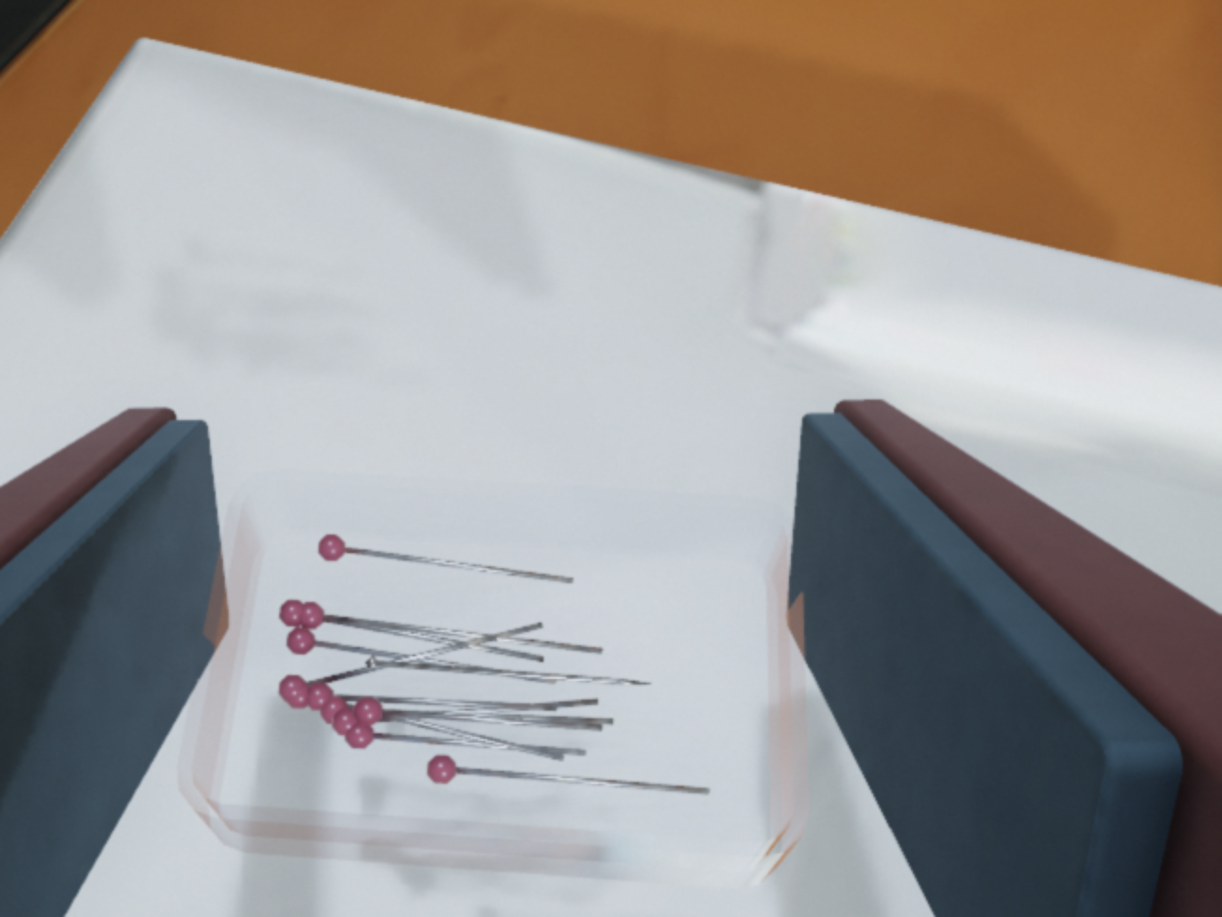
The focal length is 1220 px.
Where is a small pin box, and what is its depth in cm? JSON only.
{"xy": [257, 779], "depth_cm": 10.7}
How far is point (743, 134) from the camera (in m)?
0.258
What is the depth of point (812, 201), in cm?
17.4
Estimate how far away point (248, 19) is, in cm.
27.4
